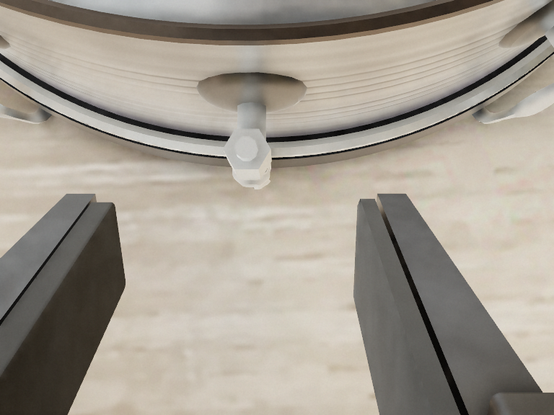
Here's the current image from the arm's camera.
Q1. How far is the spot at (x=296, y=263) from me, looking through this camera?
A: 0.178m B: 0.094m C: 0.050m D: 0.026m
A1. A

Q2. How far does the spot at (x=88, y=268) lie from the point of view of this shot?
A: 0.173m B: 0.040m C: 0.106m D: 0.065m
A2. D

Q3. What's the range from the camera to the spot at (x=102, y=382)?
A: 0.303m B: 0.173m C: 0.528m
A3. B

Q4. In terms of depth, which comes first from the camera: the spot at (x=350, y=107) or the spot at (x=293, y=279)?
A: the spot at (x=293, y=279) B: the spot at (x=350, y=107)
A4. B

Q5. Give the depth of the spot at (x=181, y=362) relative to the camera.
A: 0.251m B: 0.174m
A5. B

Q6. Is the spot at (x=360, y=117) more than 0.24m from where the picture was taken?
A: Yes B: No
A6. B

